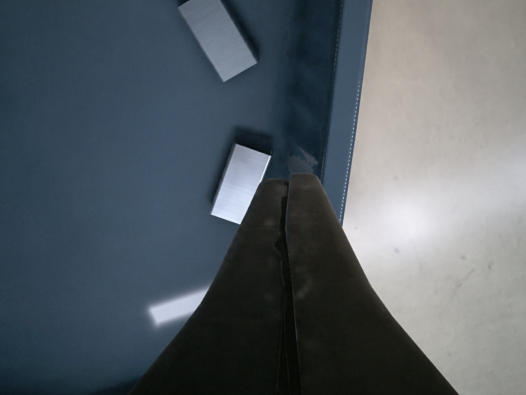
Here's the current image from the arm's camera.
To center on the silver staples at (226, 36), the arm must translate left.
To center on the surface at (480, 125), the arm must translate right.
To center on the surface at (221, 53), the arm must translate left.
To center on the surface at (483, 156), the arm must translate right.
